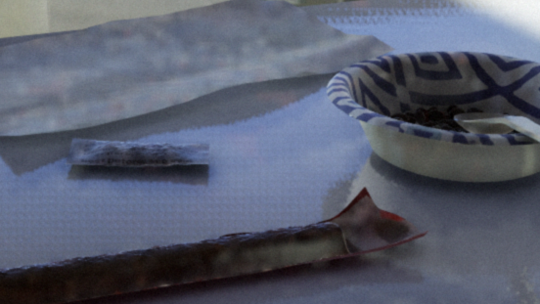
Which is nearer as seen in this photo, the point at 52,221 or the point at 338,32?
the point at 52,221

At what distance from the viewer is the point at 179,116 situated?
2.648 ft

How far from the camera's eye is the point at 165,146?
0.74 metres

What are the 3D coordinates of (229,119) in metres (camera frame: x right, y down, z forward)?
(-0.024, -0.019, 0.805)

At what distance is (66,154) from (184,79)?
0.434 ft

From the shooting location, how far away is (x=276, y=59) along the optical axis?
2.946 feet

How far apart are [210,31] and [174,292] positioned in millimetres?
389

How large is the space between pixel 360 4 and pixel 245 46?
6.15 inches

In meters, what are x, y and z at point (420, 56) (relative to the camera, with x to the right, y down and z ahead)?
(0.088, -0.056, 0.808)

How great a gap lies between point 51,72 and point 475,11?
0.35 m

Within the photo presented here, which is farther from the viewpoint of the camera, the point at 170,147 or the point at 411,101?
the point at 411,101

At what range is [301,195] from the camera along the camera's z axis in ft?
2.31

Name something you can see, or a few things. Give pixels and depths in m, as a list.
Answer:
- dark long stick (200,258): 0.601 m
- paper sheet (60,65): 0.883 m
- small wrapped packet (132,154): 0.728 m
- spoon (520,122): 0.698 m

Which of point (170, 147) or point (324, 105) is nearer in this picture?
point (170, 147)

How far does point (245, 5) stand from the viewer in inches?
40.29

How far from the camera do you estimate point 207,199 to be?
0.69m

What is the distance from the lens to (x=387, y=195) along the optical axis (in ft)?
2.32

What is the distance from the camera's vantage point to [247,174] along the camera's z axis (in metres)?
0.73
